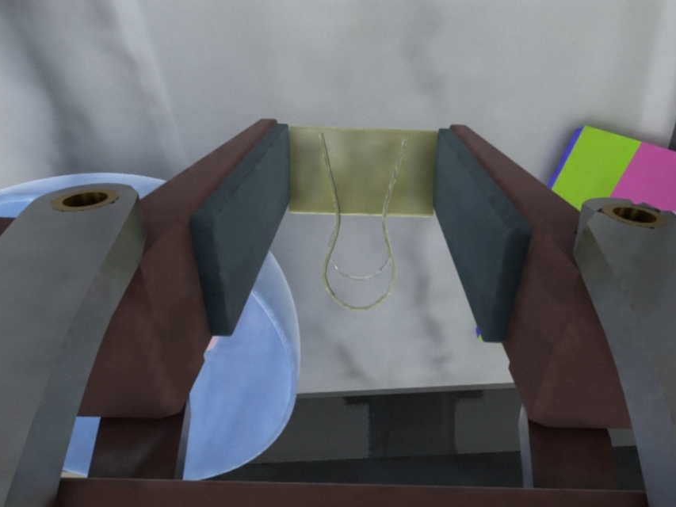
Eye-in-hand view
**Question:** Tell me the distance from the viewpoint to the yellow binder clip at x=369, y=185. (in m) A rough figure will do. Return JSON.
**Answer:** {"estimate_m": 0.11}

**Question:** Relative to the camera, is point x=314, y=399 nearer than point x=480, y=330? Return JSON.
**Answer:** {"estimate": false}

**Question:** How distant is point x=480, y=330 from the yellow binder clip at x=369, y=185, in m? A rough figure will do. Return JSON.
**Answer:** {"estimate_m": 0.06}

**Question:** Which is at less depth: point x=441, y=458 or point x=610, y=429? Return JSON.
**Answer:** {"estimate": "point x=610, y=429"}

**Question:** Looking at this photo, what's the depth of point x=514, y=454, in m? A rough figure will do. Return JSON.
**Answer:** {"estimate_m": 0.35}

**Question:** Tell me the distance between the camera and point x=213, y=256. (in m) A rough figure will do. Return JSON.
**Answer:** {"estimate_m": 0.06}

**Question:** distance point x=414, y=502 and point x=441, y=458
(in m) A rough figure will do. Return JSON.
**Answer:** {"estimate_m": 0.39}

**Question:** Camera distance of point x=414, y=502, in m? A rough figure will do. Return JSON.
**Answer:** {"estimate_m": 0.02}

